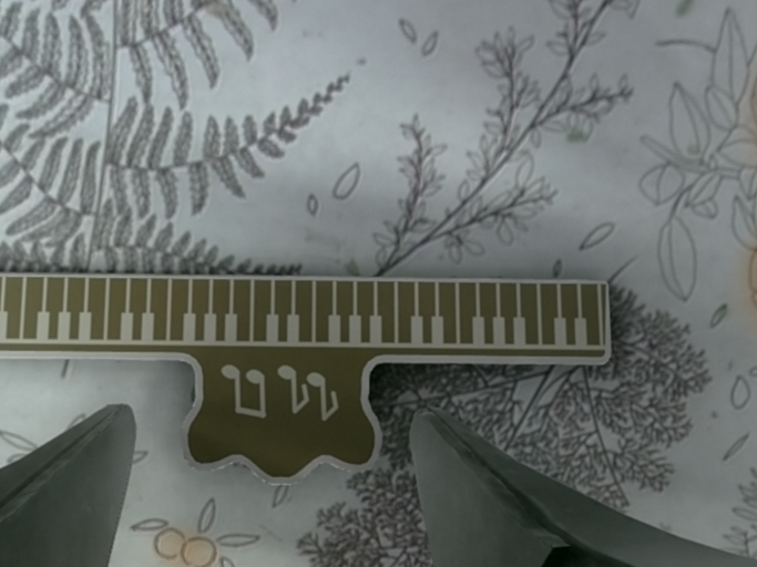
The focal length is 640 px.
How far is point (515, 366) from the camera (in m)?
0.157
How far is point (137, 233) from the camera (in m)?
0.147
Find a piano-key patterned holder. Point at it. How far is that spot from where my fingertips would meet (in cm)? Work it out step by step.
Where the fingertips would meet: pixel (272, 400), depth ≈ 14.0 cm
Piano-key patterned holder: pixel (272, 341), depth ≈ 14.3 cm
Forward = object depth − fingertip depth = 14.3 − 14.0 = 0.3 cm
Right of the fingertips ≈ 0.0 cm
Down from the fingertips ≈ -1.3 cm
Distance = √(forward² + right² + down²) = √(0.3² + 0.0² + (-1.3)²) = 1.3 cm
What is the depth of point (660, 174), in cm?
14.5
